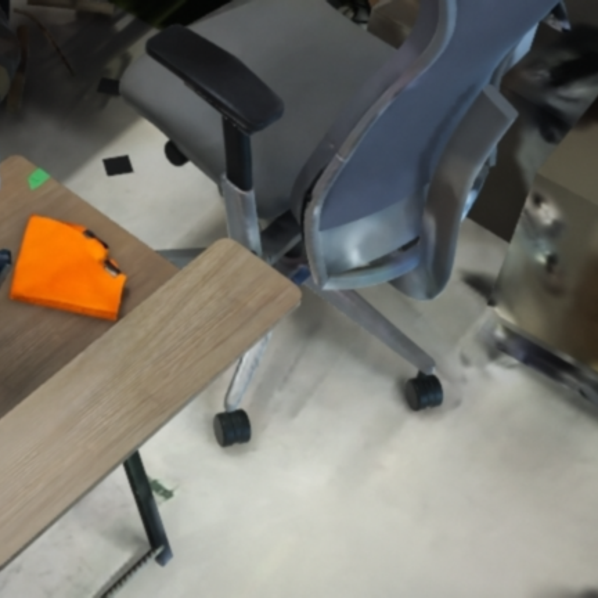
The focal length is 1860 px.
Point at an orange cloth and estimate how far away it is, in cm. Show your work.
Pixel: (65, 265)
Endpoints: (19, 256), (124, 281)
Size in the image = √((124 − 19)² + (281 − 256)²) = 108 px
True size ≈ 15.9 cm
Distance = focal length × true size / size in the image = 1860 × 15.9 / 108 = 273.8 cm
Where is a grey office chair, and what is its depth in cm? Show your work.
Pixel: (410, 154)
Endpoints: (123, 100), (473, 202)
Size in the image = √((473 − 123)² + (202 − 100)²) = 365 px
True size ≈ 64.0 cm
Distance = focal length × true size / size in the image = 1860 × 64.0 / 365 = 326.1 cm
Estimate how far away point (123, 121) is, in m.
3.893
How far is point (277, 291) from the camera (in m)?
2.569
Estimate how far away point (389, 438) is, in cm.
344.3
